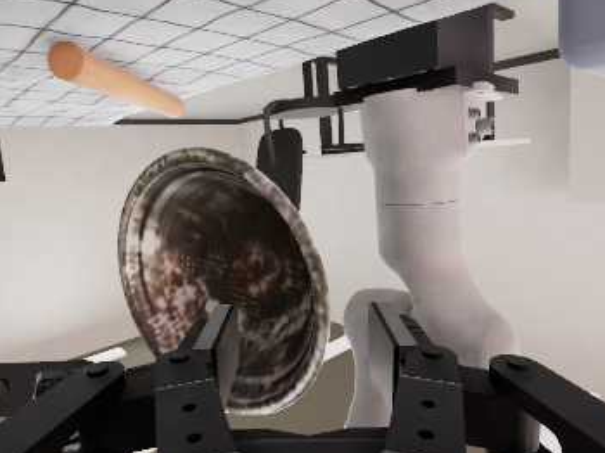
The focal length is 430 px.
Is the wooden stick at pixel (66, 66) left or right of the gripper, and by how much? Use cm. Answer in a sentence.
Measured sideways from the fingers, the position of the wooden stick at pixel (66, 66) is 14.9 centimetres left.
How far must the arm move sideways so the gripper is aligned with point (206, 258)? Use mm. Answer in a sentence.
In the left-right direction, point (206, 258) is displaced from the claw by 56 millimetres left.
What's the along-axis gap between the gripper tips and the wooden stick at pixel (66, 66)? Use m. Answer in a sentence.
Projected onto the approach axis, the distance from the fingertips to the wooden stick at pixel (66, 66) comes to 0.147 metres.
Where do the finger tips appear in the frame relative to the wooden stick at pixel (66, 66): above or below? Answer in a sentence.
In the frame, the finger tips are below the wooden stick at pixel (66, 66).
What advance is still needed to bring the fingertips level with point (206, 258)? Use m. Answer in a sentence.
Ignoring sideways offset, point (206, 258) is ahead of the fingertips along the gripper's pointing direction by 0.111 metres.
